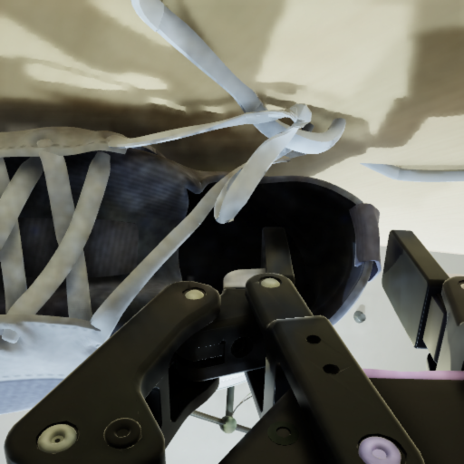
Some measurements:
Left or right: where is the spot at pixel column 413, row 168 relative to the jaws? I'd say right.
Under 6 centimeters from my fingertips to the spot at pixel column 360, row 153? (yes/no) yes
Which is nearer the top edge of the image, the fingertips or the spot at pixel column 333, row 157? The spot at pixel column 333, row 157 is nearer the top of the image than the fingertips.
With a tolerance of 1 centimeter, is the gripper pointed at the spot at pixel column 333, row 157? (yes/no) no
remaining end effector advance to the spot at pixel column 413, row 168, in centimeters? Approximately 2.7 centimeters.
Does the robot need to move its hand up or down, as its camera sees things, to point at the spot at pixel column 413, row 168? The gripper should go up.
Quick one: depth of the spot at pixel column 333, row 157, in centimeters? I'd say 17.4 centimeters.
